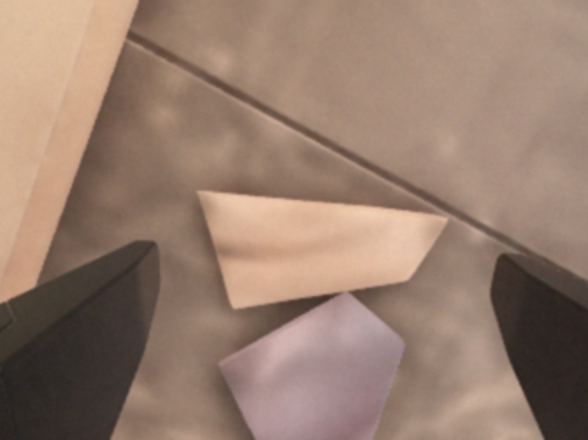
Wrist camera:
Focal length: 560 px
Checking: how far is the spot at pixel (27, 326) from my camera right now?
6.9 cm.

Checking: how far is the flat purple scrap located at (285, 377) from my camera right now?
14.2 cm.

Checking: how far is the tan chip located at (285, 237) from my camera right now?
12.9 cm.

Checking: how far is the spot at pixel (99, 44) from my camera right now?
9.6 cm.

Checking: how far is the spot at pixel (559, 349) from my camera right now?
8.7 cm.

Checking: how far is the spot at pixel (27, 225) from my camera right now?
10.3 cm.

